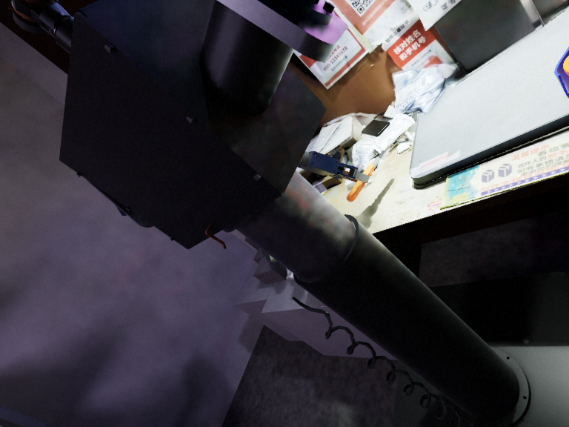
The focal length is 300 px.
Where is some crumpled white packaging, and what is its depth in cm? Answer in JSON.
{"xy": [390, 116], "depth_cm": 109.2}
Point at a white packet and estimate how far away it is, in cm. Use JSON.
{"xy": [325, 135], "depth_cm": 122.9}
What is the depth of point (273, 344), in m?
2.174
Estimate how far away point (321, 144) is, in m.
1.192
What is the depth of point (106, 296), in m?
1.845
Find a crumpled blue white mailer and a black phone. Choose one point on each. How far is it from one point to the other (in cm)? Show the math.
Crumpled blue white mailer: pixel (416, 86), depth: about 101.0 cm
Black phone: pixel (378, 127), depth: about 109.1 cm
Gap across the image: about 15.4 cm
Depth gap = 109.1 - 101.0 = 8.1 cm
Straight-line distance = sqrt(gap across the image^2 + depth gap^2) = sqrt(15.4^2 + 8.1^2) = 17.4 cm
